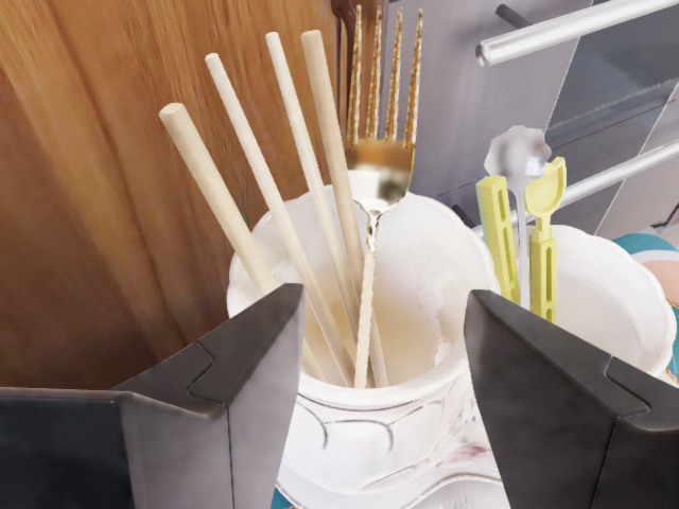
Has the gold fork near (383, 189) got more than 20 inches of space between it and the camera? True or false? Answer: false
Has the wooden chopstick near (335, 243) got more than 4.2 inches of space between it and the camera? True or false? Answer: true
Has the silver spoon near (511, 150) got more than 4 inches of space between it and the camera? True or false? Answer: true
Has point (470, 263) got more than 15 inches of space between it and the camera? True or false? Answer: false
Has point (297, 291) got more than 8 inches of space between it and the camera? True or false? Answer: false
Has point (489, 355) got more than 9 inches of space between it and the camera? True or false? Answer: false
